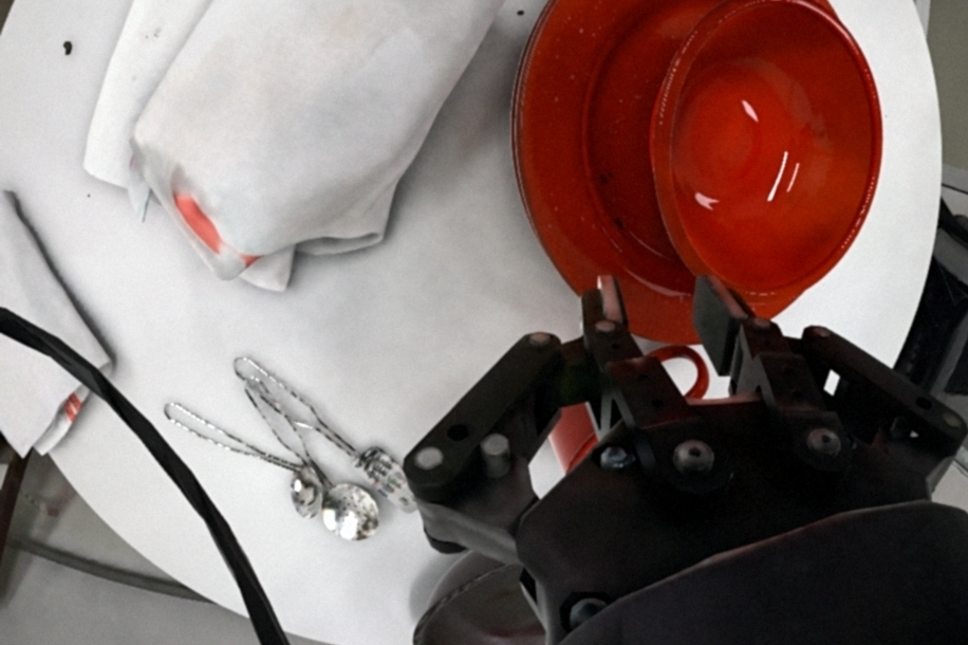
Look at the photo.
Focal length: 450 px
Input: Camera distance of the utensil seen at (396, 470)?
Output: 298 millimeters from the camera.
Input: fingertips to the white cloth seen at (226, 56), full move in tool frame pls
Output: The hand-frame displacement from the fingertips to the white cloth seen at (226, 56) is 171 millimeters to the left, 103 millimeters up and 8 millimeters forward.
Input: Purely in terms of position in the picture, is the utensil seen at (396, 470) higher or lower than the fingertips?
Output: The utensil seen at (396, 470) is lower in the picture.
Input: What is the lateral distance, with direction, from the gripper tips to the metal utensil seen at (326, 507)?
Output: Probably 205 millimeters to the left.
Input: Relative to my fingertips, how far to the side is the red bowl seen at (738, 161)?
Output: 73 millimeters to the right to line up with the red bowl.
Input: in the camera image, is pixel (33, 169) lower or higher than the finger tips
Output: In the camera image, pixel (33, 169) appears higher than the finger tips.
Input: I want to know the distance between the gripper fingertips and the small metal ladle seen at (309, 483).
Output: 268 millimeters away.
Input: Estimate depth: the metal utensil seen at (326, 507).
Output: Its depth is about 292 millimeters.
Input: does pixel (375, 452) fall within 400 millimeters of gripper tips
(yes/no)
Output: Yes
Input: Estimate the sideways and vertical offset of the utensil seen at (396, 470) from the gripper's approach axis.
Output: In the gripper's frame, pointing the fingers straight at the utensil seen at (396, 470) calls for a shift of 147 millimeters to the left and 165 millimeters down.
